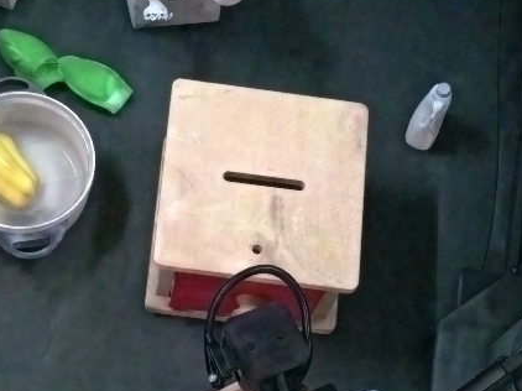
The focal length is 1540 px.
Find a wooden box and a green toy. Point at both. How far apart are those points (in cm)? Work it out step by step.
Wooden box: at (217, 227), depth ≈ 111.7 cm
Green toy: at (109, 93), depth ≈ 126.4 cm
Offset in the image plane ≈ 13.9 cm
Depth offset = 126.4 - 111.7 = 14.7 cm
Total distance = √(offset in the image plane² + depth offset²) = √(13.9² + 14.7²) = 20.2 cm
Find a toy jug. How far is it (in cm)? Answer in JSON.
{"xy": [418, 125], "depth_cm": 124.8}
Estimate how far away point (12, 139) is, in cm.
124.3
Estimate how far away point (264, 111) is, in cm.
115.3
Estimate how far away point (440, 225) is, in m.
1.256
